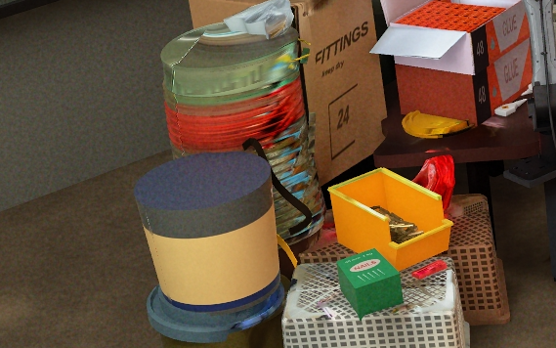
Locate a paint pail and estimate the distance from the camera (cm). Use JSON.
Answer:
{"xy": [225, 217], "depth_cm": 287.0}

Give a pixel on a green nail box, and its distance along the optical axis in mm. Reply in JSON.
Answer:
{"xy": [362, 280], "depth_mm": 2921}

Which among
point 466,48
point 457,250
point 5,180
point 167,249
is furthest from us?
point 5,180

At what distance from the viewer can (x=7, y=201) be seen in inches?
159.92

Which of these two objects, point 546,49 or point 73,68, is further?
point 73,68

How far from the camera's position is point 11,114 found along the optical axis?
400.1 centimetres

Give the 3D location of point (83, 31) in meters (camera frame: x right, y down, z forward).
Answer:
(-0.499, -0.365, 4.046)

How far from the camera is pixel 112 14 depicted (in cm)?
407.7

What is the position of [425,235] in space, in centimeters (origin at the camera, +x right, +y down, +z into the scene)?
(28.4, 11.7, 303.5)

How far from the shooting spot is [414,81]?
3.48 m

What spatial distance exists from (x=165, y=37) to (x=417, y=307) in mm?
1501

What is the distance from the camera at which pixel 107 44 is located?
13.428 ft

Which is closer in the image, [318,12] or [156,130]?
[318,12]

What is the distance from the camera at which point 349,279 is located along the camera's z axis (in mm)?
2932

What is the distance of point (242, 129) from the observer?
306.0cm

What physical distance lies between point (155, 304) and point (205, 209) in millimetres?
303

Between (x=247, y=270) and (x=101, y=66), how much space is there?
51.74 inches

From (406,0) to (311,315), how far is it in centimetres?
88.8

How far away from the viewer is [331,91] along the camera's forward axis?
11.099 feet
